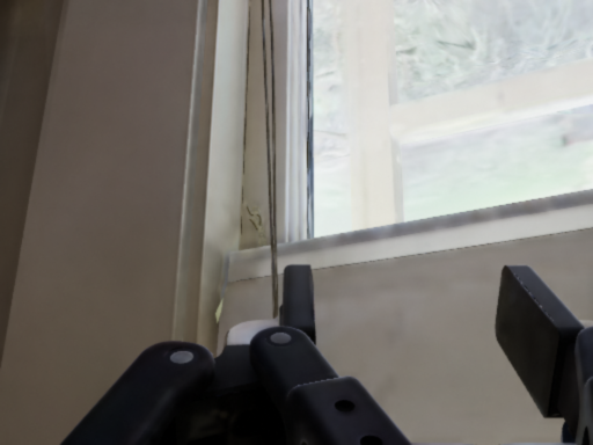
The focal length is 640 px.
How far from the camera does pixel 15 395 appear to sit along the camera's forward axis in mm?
442

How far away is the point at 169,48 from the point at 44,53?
0.508 ft

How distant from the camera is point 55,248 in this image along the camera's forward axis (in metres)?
0.474

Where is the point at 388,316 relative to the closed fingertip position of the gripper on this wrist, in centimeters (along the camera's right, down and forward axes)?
(2.4, 3.5, 19.4)

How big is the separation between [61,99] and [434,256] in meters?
0.340

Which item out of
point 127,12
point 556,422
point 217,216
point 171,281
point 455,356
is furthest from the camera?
point 127,12

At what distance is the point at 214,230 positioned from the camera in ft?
1.461

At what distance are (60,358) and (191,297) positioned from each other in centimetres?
10.3

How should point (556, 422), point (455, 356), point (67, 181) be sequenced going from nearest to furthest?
point (556, 422) → point (455, 356) → point (67, 181)

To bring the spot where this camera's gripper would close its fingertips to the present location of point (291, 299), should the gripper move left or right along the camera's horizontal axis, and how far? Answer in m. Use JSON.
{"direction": "left", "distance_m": 0.030}

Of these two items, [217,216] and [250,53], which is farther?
[250,53]

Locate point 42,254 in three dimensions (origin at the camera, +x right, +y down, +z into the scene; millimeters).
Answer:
(-190, 24, 478)

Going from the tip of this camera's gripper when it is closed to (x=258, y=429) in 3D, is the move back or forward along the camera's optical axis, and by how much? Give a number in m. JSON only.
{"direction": "back", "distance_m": 0.051}

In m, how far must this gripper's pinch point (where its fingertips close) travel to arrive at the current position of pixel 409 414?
0.189

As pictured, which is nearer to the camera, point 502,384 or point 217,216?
point 502,384

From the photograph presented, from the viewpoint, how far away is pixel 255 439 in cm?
12.2

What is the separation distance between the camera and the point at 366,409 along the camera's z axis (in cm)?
9.4

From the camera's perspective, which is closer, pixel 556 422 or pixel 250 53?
pixel 556 422

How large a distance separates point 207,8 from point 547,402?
44.3cm

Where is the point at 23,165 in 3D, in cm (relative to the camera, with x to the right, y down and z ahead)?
(-23.0, -4.8, 53.9)

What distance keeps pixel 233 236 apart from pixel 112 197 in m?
0.092

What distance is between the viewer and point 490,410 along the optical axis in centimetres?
32.2

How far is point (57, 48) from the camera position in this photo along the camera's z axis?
0.557 metres

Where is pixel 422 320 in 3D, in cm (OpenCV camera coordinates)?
(7.0, 5.5, 35.6)

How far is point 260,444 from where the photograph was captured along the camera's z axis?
123 mm

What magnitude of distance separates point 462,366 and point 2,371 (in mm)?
320

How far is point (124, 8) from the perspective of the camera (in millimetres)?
535
